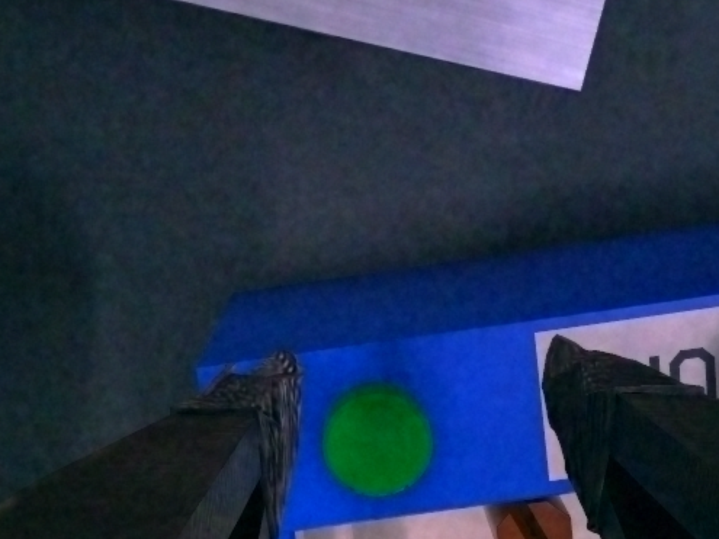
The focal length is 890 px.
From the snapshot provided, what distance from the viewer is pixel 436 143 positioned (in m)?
0.262

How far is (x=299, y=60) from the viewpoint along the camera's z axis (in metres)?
0.256

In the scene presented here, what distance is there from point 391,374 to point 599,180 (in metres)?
0.104

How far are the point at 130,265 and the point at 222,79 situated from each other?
6.2 cm

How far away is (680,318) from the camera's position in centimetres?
19.9

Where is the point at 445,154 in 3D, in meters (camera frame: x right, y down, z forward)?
(0.025, -0.034, 0.263)

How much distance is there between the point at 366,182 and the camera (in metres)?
0.264

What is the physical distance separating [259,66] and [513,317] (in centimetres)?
10.8

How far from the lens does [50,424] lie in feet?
0.909

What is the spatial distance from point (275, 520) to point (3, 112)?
17.8 cm

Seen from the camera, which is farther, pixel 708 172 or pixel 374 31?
pixel 708 172

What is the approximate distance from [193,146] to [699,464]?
19.5 centimetres

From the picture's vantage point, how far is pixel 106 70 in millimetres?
255

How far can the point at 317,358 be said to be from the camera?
0.652 ft

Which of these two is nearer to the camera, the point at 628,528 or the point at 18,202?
the point at 628,528

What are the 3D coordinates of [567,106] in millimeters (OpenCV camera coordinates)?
(60, -47, 261)

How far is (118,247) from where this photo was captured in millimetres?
266

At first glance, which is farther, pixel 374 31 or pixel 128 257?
pixel 128 257

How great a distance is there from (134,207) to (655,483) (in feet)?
0.632

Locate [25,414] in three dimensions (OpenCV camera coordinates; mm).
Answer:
(-104, 45, 276)

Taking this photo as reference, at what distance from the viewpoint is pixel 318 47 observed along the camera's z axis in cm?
25.5

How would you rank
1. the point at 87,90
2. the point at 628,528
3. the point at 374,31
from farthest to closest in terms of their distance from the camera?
the point at 87,90 > the point at 374,31 > the point at 628,528

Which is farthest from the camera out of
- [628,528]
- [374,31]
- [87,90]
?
[87,90]
